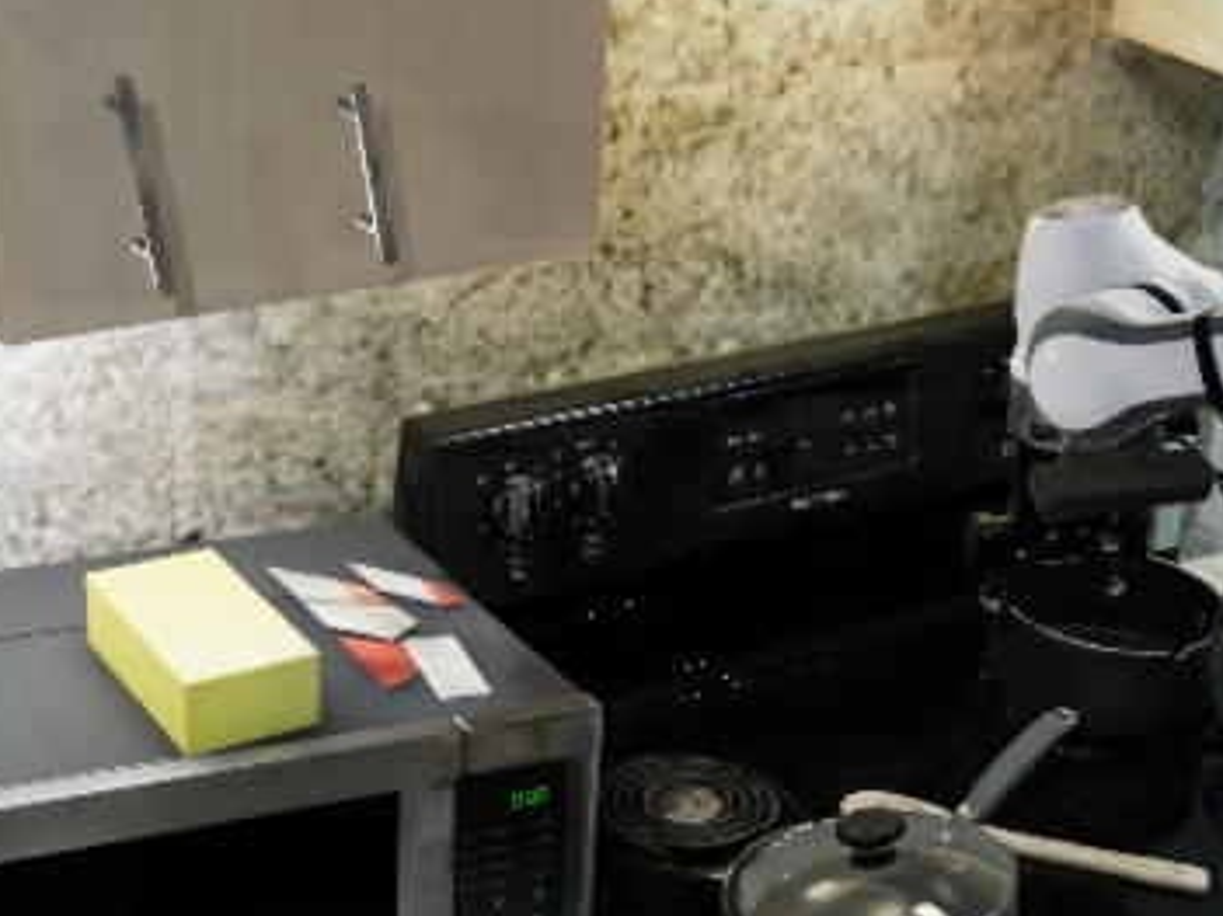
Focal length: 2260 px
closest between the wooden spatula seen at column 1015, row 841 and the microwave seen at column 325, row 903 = the microwave
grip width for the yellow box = 0.10 m
